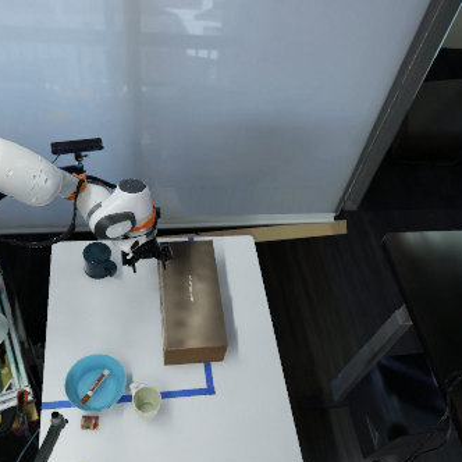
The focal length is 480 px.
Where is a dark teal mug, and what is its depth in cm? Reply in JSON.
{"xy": [102, 252], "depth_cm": 166.9}
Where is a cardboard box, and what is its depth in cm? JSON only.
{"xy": [203, 337], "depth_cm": 150.5}
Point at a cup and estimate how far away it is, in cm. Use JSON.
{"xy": [149, 404], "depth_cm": 148.3}
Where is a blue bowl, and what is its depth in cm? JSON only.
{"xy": [102, 395], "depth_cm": 147.8}
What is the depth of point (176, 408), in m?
1.492
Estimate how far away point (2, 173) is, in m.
0.973
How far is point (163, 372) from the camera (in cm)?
155.2
